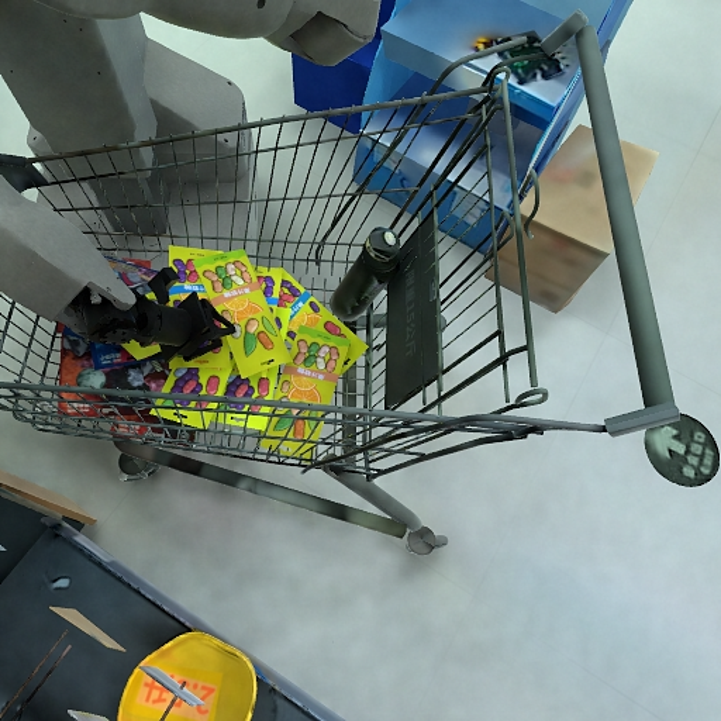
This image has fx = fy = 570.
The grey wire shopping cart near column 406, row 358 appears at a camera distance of eighty-five centimetres.
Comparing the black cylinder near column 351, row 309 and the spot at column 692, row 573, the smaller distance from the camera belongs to the black cylinder near column 351, row 309.
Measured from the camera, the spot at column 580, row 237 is one hundred thirty-three centimetres away.
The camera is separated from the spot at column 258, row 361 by ninety-seven centimetres.
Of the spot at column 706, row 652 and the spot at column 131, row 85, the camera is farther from the spot at column 706, row 652.
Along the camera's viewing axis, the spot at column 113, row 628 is one hundred seven centimetres out.
